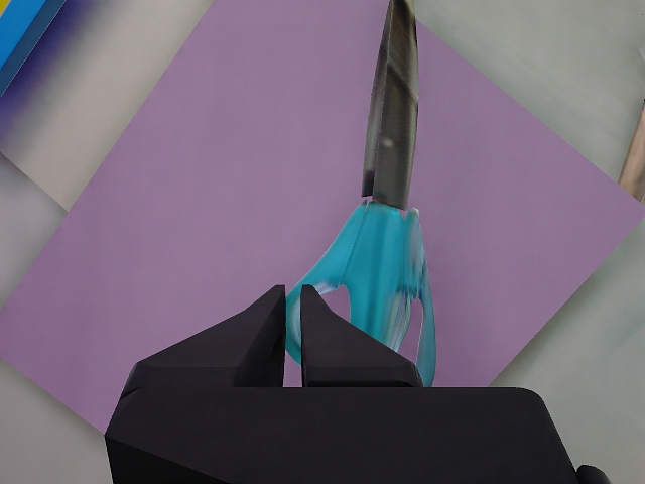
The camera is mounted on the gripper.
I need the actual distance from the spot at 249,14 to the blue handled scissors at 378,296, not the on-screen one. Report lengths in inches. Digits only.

5

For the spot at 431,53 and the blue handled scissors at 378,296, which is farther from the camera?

spot at 431,53

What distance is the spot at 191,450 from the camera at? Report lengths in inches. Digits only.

4

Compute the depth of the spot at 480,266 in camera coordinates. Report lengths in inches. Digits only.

9

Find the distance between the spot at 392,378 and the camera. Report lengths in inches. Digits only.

4

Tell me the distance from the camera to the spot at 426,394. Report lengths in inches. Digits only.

4

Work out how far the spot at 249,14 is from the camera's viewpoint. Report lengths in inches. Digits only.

9

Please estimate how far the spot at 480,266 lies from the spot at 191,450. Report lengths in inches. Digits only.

6

